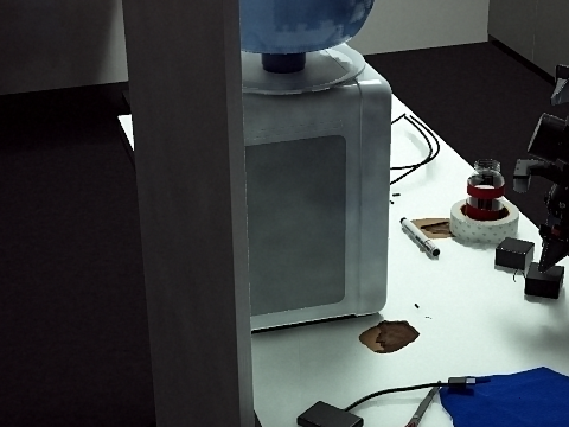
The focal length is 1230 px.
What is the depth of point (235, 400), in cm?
164.1
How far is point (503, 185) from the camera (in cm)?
202.5
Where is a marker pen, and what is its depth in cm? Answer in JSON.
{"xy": [420, 239], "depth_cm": 203.3}
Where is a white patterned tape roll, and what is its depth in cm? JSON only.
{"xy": [471, 233], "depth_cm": 203.7}
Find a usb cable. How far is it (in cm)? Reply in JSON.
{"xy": [455, 381], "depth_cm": 162.8}
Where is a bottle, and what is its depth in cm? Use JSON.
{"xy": [492, 180], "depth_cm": 201.6}
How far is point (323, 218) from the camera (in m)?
1.719
